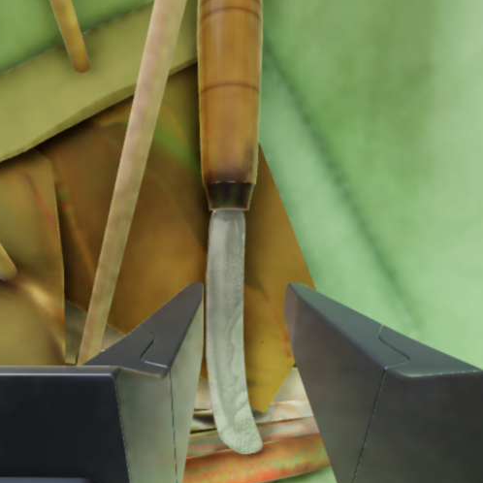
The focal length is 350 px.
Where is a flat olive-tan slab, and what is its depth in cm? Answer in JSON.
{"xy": [12, 106], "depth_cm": 12.2}
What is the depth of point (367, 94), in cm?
11.8
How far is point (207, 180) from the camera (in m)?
0.126
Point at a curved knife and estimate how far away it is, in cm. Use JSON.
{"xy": [240, 85], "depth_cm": 11.7}
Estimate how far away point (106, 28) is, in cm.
13.1
